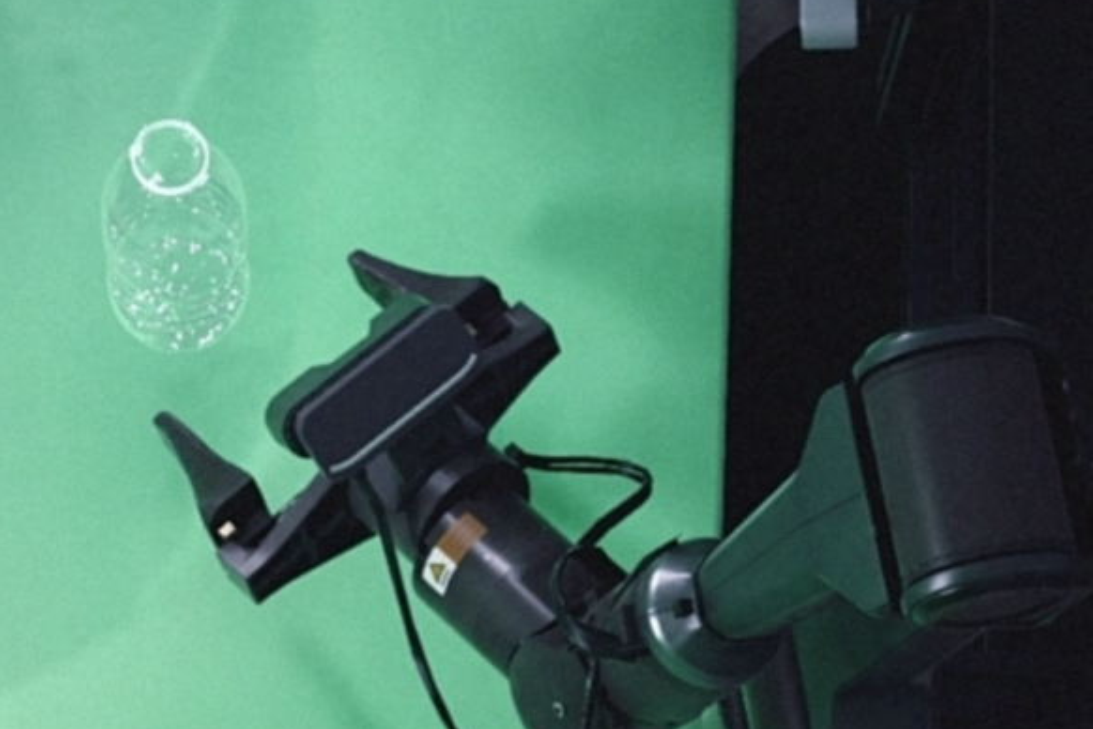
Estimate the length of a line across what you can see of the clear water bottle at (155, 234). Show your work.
True size ≈ 5.9 cm
Edges: (103, 238), (247, 228)
Apparent size = √((247 - 103)² + (238 - 228)²) = 144 px
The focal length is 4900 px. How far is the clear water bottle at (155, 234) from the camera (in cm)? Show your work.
Depth = focal length · true size / apparent size = 4900 · 5.9 / 144 = 200.8 cm
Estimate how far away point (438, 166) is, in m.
2.132
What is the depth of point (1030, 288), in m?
2.182
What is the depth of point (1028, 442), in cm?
165.8
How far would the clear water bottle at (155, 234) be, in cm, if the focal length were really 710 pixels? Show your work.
Depth = focal length · true size / apparent size = 710 · 5.9 / 144 = 29.1 cm
